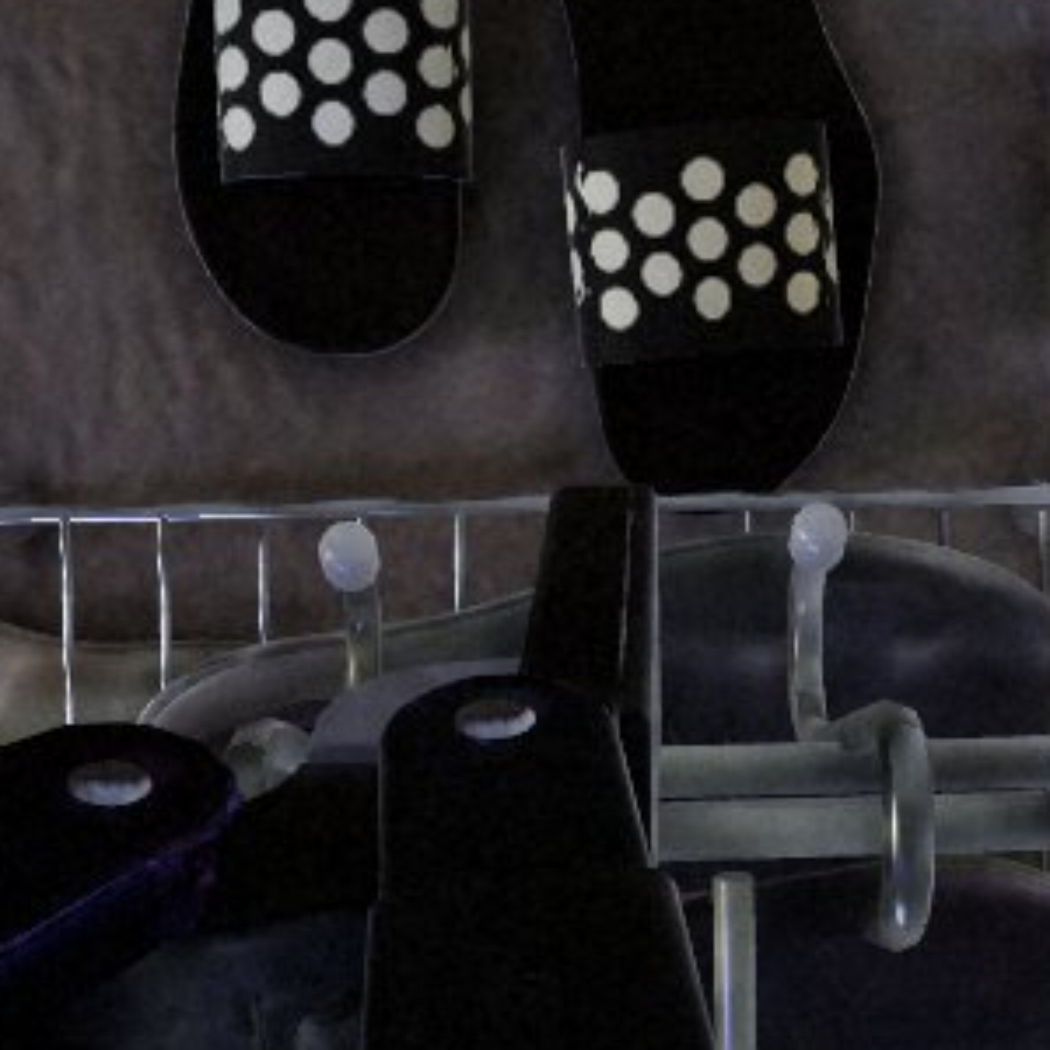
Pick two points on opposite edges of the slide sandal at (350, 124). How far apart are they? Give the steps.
True size: about 10.9 cm
Edges: (175, 124), (471, 124)
Size in pixels = 471 - 175 = 296 px
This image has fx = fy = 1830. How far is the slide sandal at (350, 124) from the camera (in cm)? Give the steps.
Depth = focal length * true size / size in pixels = 1830 * 10.9 / 296 = 67.4 cm
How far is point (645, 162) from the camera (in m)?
0.650
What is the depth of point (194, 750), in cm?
9.1
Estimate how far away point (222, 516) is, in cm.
56.2
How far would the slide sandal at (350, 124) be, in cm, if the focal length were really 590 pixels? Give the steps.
Depth = focal length * true size / size in pixels = 590 * 10.9 / 296 = 21.7 cm
